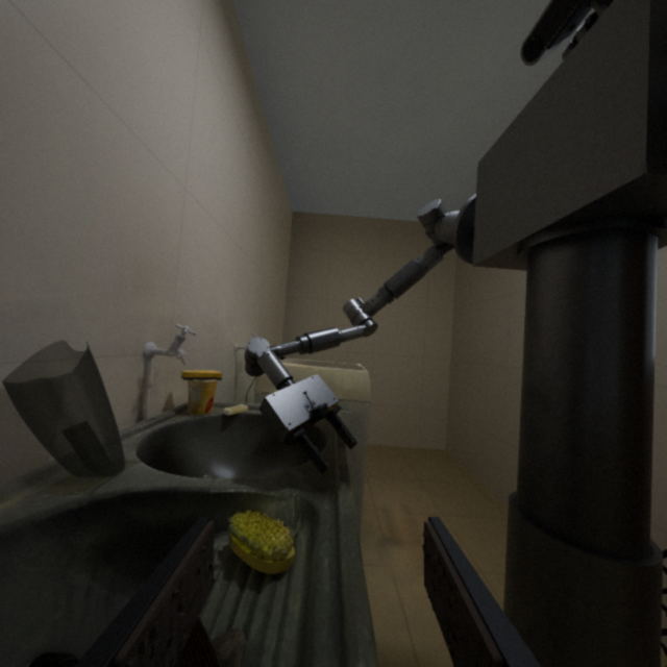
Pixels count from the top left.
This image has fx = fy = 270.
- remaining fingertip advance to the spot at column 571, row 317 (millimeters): 242
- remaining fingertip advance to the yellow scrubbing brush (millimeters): 264
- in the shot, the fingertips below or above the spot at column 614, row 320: below
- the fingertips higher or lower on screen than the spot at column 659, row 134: lower
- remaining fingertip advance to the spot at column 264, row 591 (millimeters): 235
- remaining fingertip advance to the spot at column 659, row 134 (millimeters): 140
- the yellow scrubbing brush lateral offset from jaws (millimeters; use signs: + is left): +104
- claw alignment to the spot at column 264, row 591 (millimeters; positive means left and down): (+81, +233)
